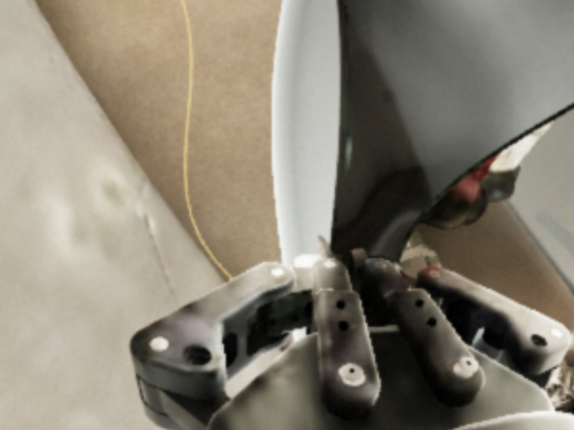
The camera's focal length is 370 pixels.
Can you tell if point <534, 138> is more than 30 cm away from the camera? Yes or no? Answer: Yes.
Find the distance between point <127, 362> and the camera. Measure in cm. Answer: About 39.7 cm.
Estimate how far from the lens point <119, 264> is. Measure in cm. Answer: About 47.5 cm.
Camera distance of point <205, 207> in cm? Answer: About 83.5 cm.
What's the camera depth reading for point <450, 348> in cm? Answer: About 7.8 cm.
